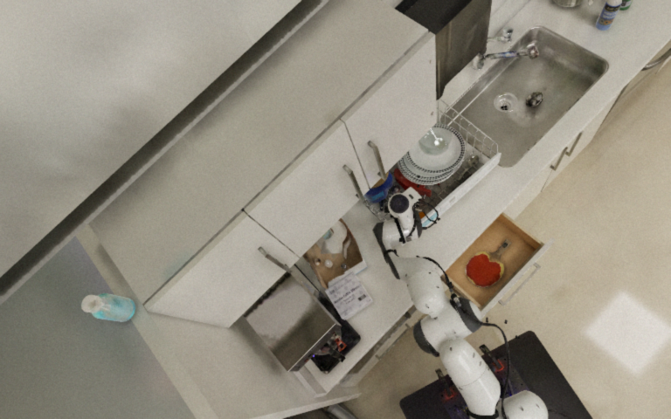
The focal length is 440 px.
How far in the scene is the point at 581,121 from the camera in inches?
76.41

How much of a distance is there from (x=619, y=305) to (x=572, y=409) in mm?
1109

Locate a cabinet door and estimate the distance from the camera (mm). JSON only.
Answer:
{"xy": [381, 136], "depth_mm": 1335}

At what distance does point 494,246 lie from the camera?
2001 millimetres

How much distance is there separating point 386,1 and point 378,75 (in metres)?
0.467

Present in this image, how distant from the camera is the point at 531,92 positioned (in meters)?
2.192

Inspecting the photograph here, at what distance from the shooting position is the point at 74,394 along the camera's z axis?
1040 millimetres

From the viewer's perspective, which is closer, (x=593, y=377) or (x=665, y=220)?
(x=593, y=377)

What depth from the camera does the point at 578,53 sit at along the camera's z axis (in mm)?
2107

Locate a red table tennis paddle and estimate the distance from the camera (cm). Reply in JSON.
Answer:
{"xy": [484, 271], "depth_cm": 196.3}

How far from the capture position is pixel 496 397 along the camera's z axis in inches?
48.55

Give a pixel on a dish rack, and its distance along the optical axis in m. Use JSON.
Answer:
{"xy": [468, 185], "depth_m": 1.848}

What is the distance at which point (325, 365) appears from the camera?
5.977 ft

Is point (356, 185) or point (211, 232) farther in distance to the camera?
point (356, 185)

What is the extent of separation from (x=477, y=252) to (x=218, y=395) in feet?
4.466

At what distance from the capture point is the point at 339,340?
147.1 centimetres

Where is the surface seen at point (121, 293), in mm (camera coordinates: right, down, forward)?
(-538, 212, 1104)

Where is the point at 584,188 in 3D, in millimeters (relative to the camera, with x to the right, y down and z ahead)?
(1519, -126, 2678)

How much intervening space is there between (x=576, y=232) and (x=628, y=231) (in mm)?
276

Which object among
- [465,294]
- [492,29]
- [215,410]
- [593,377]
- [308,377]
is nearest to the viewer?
[215,410]
